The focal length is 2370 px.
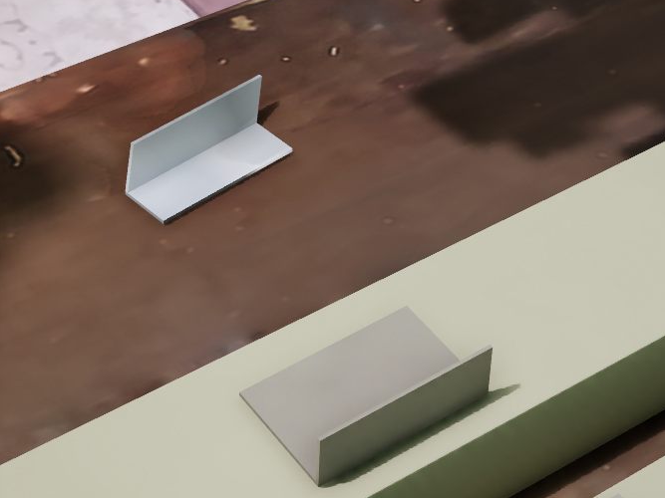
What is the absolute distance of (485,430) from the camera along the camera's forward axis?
0.738m

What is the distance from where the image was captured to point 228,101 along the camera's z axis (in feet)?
2.964

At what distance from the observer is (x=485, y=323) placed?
775 millimetres

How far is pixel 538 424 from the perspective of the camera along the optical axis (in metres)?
0.754

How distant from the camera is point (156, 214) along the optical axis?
86.8 centimetres

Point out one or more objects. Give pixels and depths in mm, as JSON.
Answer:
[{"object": "bracket", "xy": [157, 159], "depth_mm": 885}]

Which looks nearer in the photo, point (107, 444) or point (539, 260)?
point (107, 444)

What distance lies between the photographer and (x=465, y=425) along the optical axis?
0.739 metres

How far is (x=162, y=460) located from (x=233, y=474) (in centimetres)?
2.3

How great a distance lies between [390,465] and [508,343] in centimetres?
6.9

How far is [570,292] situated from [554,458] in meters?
0.057

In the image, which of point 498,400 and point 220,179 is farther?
point 220,179

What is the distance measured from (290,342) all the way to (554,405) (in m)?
0.088

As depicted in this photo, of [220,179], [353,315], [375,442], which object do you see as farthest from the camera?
[220,179]

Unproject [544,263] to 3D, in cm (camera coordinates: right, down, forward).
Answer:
(7.2, 0.5, 79.9)

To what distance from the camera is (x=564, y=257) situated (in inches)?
31.56

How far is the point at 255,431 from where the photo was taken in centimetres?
73.5

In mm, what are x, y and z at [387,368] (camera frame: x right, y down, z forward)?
(17, 38, 755)
